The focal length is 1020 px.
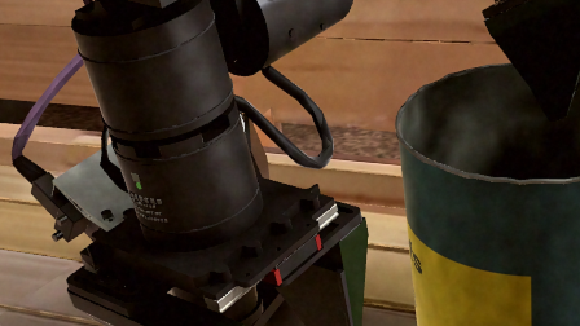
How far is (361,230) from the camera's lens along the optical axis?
1.584 feet

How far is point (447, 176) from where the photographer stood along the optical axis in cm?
56.7

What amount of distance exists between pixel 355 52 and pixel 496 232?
810mm

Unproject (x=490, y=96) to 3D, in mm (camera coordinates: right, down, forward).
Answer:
(137, -46, 697)

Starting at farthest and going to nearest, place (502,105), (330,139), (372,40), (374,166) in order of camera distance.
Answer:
(372,40)
(374,166)
(502,105)
(330,139)

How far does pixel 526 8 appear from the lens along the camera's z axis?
2.013ft

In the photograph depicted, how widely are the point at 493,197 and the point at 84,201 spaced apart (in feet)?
0.715

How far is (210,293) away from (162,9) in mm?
118

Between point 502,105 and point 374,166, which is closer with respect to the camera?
point 502,105

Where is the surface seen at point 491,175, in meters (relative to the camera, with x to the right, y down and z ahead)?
(0.143, 0.009, 0.723)

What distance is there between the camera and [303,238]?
450 mm

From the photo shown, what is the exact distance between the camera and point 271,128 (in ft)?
1.481

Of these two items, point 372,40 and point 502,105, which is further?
point 372,40

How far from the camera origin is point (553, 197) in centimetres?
54.2

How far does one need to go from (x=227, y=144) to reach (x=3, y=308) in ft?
1.638

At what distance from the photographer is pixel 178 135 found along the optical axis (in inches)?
16.55

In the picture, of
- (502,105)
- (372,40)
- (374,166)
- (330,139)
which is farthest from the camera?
(372,40)

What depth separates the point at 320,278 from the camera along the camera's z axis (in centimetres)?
48.8

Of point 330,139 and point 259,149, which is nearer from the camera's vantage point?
point 330,139

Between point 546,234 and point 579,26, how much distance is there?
0.135 metres

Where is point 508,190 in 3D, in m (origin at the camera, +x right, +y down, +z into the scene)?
(0.118, 0.015, 0.547)

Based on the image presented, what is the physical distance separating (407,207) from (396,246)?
24.7 centimetres

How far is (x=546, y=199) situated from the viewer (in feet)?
1.784
